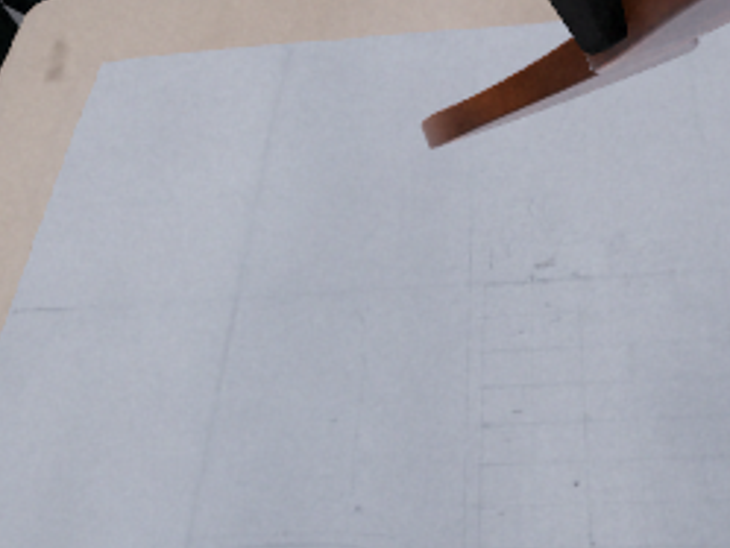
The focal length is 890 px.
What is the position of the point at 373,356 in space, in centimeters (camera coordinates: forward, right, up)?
(44.3, 0.6, -4.1)

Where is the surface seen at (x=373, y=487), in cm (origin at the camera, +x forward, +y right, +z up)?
(40.4, 0.6, -9.7)

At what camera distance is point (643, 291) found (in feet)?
1.40

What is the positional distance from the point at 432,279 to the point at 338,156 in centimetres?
10.8

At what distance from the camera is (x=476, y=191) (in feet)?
1.60

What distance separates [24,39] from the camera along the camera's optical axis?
0.69 metres

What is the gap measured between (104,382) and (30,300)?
77mm

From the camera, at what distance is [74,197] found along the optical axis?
557 mm

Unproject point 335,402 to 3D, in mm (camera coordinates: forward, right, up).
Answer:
(434, -12, -62)

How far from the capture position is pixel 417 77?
54.9 centimetres

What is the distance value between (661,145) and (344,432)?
23.1 cm

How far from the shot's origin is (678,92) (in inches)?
19.47

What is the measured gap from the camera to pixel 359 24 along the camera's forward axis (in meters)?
0.62

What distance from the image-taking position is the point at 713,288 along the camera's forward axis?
1.367 ft

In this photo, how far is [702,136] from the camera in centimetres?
47.2
